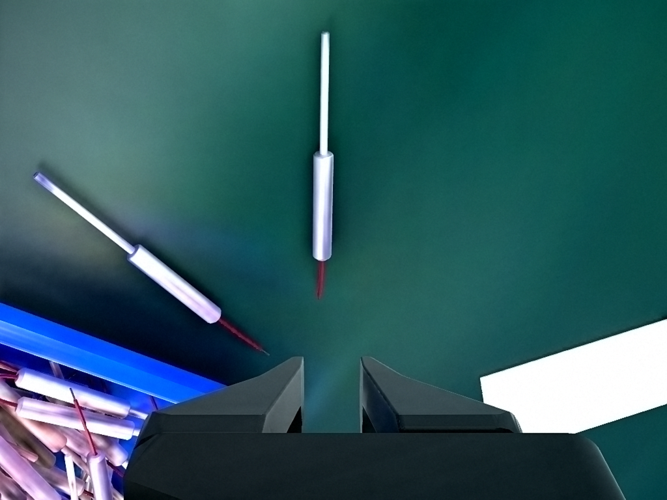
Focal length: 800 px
In the tool frame, what's the up/down move from the current aim to the spot at pixel (652, 181)?
1. 0.027 metres down
2. 0.027 metres up
2
Before grasping the spot at pixel (652, 181), should you move the gripper right?
1. No
2. Yes
2
How much should the hand move in the plane perpendicular to the gripper's axis to point right at the cylindrical component at (324, 238)?
0.003 metres left, 0.017 metres up
How far from the tips of my gripper is the spot at pixel (12, 163)?
1. 0.061 metres
2. 0.108 metres
3. 0.034 metres
2
